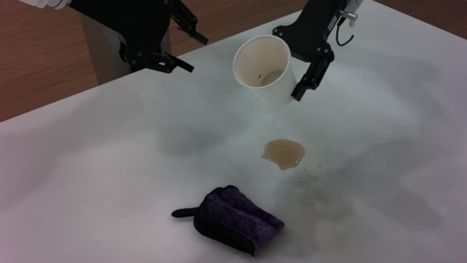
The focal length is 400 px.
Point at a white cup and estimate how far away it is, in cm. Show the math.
Location: (272, 55)
Endpoints: (256, 36), (271, 106)
Apparent size = √((271 − 256)² + (106 − 36)²) = 72 px
True size ≈ 9.5 cm
Distance = focal length × true size ÷ apparent size = 400 × 9.5 ÷ 72 = 52.8 cm
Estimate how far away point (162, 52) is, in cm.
103.5
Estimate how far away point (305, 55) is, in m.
0.522
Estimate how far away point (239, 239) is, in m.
0.533
